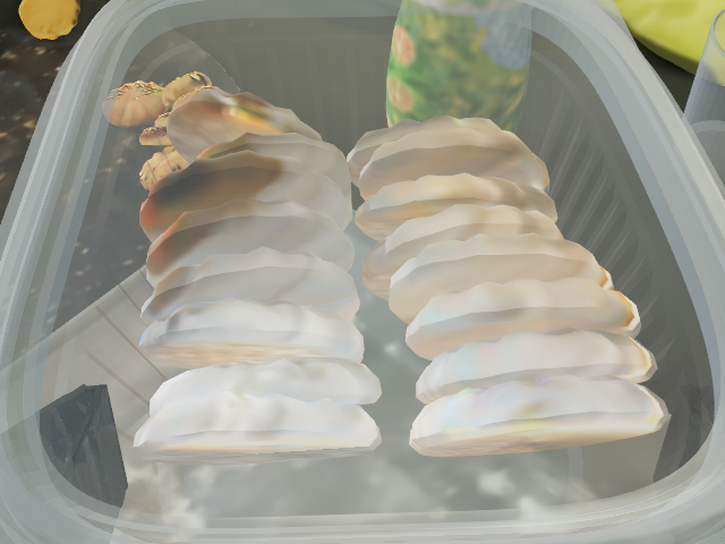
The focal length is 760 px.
how far is pixel (645,9) from pixel (31,17) in real life
Measure in cm.
approximately 41.9 cm
What's the z-distance of pixel (656,33) from the camera? Measure in cm.
approximately 51.4 cm
Camera-to-pixel (31,17) range? Measure in cm.
approximately 52.3 cm
Compute the depth of pixel (645,9) in camera coordinates. Measure in cm.
approximately 51.8 cm
Report the depth value at pixel (33,39). Measure in cm.
approximately 52.5 cm
What distance is there between pixel (675,22) and pixel (37,116)? Measure in cm.
approximately 42.2 cm
